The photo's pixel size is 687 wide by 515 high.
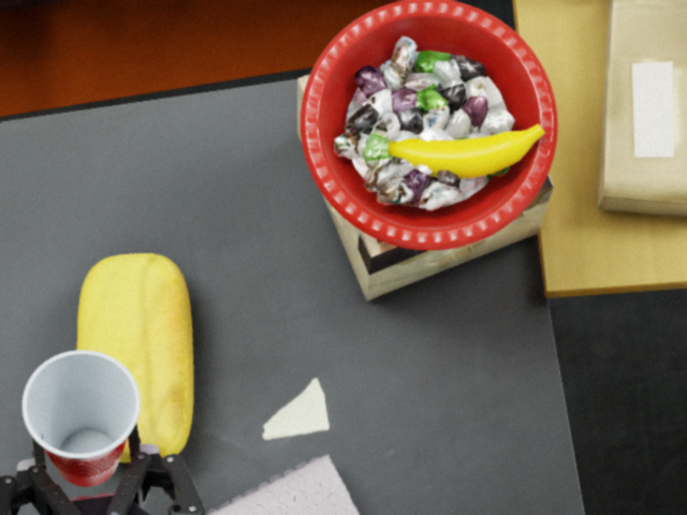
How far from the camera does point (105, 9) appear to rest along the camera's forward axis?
110.77 inches

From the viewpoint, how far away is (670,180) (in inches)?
76.95

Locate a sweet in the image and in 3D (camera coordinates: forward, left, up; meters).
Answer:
(392, 127), at (1.845, -0.034, 0.089)

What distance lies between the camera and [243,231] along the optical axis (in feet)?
6.58

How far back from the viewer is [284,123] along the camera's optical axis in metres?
2.02

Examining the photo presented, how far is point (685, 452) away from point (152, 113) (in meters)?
0.89

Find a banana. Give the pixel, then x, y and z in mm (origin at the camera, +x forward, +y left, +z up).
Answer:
(505,153), at (1825, -110, 70)

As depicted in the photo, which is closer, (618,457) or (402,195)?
(402,195)

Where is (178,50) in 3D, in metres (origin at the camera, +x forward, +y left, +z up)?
(2.803, 0.172, 0.215)

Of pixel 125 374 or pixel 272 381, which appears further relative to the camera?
pixel 272 381

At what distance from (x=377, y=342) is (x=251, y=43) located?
87.6 cm

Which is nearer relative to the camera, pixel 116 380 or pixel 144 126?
pixel 116 380

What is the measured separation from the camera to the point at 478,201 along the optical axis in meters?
1.86

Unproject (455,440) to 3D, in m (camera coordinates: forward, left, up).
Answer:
(1.970, -0.082, -0.134)

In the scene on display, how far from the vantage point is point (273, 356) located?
1984mm

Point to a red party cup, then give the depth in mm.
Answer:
(91, 432), 1833 mm

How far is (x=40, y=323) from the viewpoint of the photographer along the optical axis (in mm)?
1989

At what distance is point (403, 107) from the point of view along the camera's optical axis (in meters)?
1.85

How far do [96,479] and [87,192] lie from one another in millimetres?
291

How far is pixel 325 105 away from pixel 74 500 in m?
0.33
